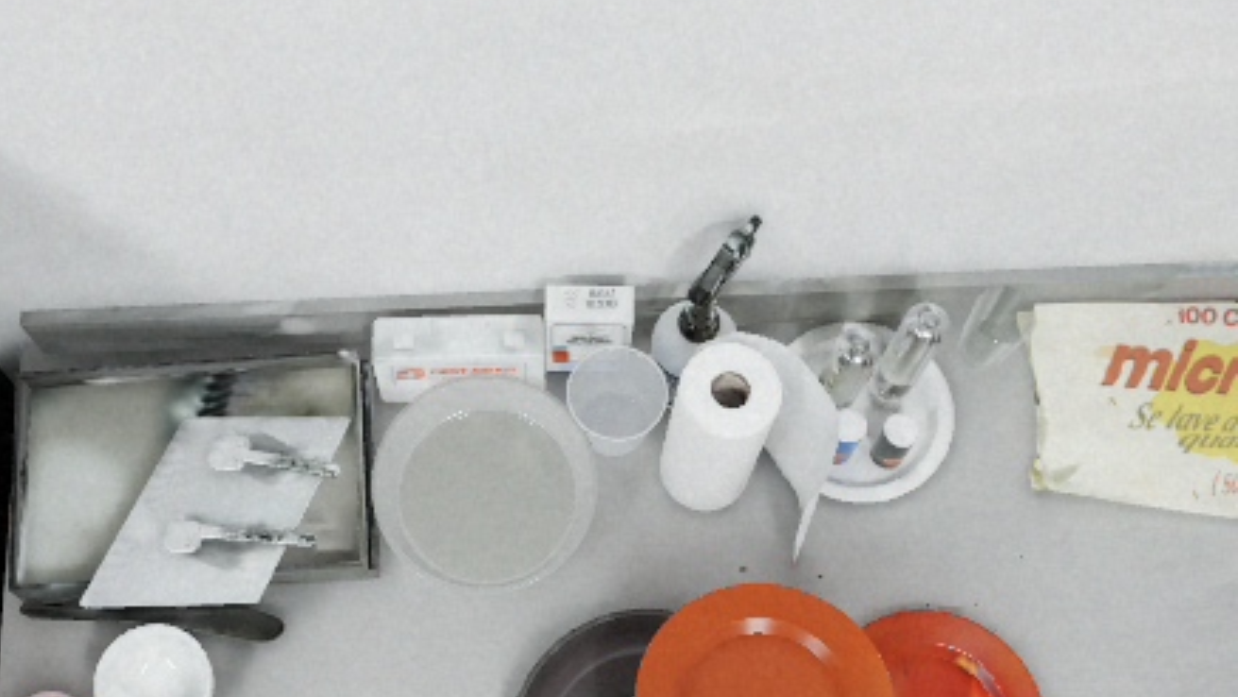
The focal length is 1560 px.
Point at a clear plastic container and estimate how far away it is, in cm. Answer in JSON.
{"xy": [446, 480], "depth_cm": 186.0}
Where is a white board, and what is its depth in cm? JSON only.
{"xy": [245, 517], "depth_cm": 175.3}
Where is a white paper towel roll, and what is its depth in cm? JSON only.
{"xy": [712, 403], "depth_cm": 160.9}
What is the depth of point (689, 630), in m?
1.618
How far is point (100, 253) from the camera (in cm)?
171.8
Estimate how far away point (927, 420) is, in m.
1.889
